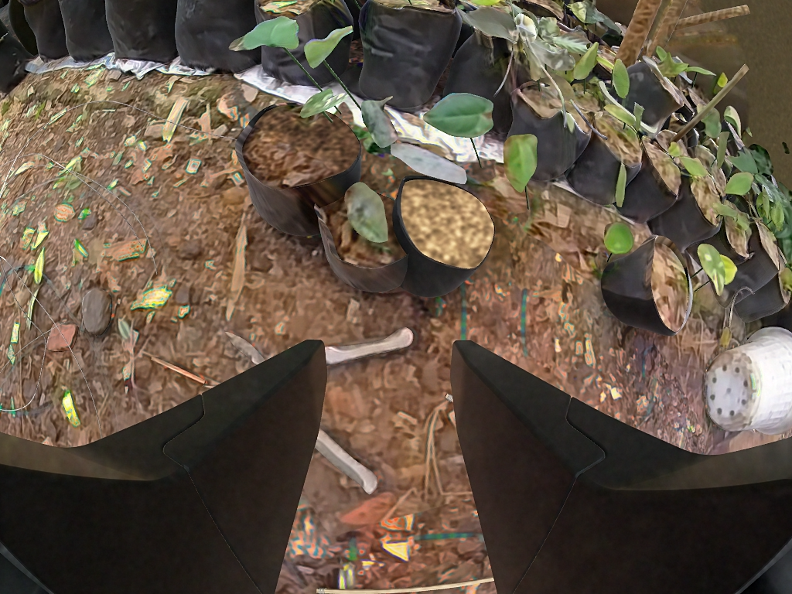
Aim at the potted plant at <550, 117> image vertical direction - Up
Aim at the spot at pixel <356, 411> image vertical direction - Down
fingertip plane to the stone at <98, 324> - 19 centimetres
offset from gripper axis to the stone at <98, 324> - 32 centimetres to the left; 8 centimetres down
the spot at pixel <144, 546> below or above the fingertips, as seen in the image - Below
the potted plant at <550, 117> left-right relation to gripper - Right
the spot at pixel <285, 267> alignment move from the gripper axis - 11 centimetres to the left; 5 centimetres down
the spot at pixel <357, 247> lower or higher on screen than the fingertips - Higher
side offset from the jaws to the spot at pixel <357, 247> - 3 centimetres to the left
